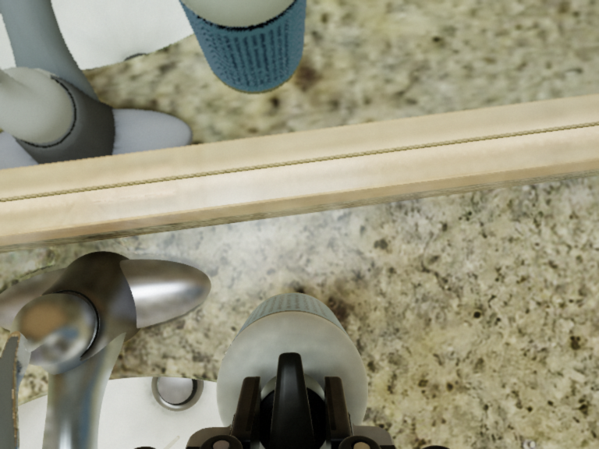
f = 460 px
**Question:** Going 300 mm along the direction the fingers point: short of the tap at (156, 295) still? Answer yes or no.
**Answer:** no

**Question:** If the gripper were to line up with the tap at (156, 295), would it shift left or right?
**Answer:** left

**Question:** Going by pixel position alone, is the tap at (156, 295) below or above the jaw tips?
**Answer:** above

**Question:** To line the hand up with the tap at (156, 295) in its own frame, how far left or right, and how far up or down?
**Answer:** 101 mm left, 14 mm down

